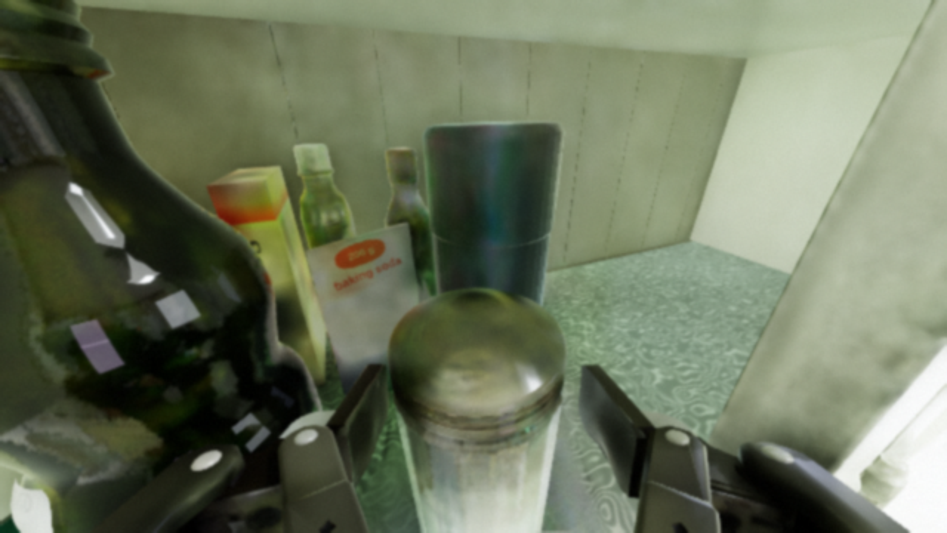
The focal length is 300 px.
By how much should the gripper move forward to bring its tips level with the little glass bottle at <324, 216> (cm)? That'd be 13.0 centimeters.
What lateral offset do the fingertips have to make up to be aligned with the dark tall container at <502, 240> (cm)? About 1.3 centimeters to the right.
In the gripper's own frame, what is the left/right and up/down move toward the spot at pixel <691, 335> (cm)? You'd move 22.4 centimeters to the right and 5.9 centimeters down.
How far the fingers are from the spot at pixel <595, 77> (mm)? 384 millimeters in a straight line.
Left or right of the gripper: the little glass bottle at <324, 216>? Looks like left.
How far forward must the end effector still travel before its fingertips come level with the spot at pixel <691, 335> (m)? The spot at pixel <691, 335>: 0.181 meters.
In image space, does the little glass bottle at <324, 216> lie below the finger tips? No.
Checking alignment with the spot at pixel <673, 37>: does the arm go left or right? From what I can see, right.
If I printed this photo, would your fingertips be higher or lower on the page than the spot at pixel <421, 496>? In the photo, the fingertips appear higher than the spot at pixel <421, 496>.
